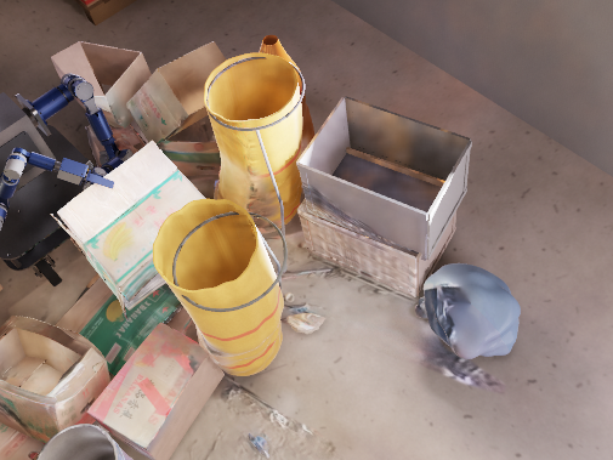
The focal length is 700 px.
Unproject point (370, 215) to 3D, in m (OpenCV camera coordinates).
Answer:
(0.233, -0.053, 2.533)

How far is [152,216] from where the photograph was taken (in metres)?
2.445

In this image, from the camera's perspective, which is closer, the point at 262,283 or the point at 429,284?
the point at 262,283

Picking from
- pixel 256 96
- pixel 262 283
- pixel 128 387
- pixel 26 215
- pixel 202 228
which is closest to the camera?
pixel 262 283

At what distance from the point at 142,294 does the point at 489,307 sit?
1290 millimetres

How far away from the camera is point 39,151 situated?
2660 mm

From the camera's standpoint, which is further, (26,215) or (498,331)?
(26,215)

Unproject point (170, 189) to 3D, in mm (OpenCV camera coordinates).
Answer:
(-482, -142, 2494)

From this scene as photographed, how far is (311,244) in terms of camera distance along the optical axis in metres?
2.896

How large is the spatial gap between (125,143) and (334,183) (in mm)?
1277

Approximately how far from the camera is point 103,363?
8.461 feet

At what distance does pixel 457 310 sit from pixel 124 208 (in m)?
1.251

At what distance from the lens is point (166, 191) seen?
2490 millimetres

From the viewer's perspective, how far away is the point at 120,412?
240.0 cm

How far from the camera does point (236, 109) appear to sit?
2.629 m

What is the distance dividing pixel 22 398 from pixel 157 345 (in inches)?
18.86

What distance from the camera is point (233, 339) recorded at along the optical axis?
221.0 centimetres
